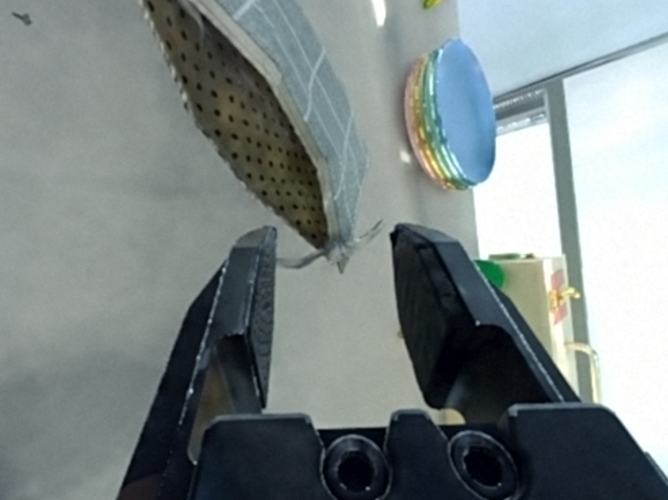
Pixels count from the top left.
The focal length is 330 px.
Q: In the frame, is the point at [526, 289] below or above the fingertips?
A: Below.
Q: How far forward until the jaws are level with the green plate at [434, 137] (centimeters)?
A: 30.7
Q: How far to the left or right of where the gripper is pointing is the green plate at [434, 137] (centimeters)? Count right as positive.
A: 14.5
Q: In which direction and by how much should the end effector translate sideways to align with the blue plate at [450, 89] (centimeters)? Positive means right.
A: 18.8
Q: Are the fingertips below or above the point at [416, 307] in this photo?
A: Above.
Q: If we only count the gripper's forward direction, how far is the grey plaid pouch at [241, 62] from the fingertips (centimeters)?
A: 10.9
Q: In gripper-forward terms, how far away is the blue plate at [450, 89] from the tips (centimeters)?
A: 39.6
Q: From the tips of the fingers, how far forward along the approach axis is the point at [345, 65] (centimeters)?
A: 32.9
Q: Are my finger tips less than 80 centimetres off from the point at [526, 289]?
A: Yes.
